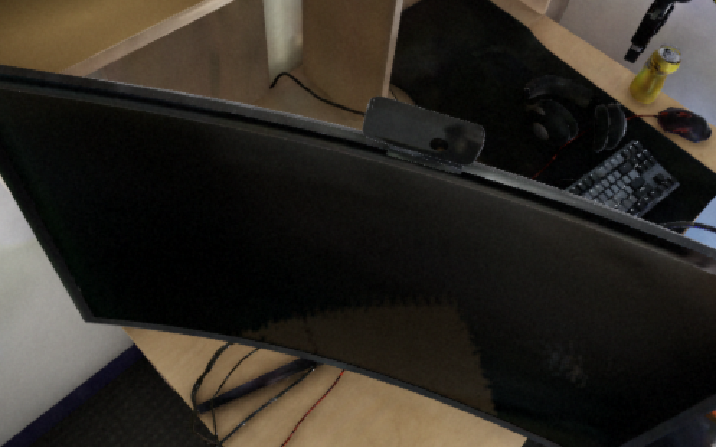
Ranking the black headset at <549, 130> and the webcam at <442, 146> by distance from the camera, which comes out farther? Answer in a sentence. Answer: I think the black headset.
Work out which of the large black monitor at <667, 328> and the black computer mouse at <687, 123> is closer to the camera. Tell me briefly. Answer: Should be the large black monitor.
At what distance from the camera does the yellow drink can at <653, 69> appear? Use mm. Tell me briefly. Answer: 1207 millimetres, roughly.
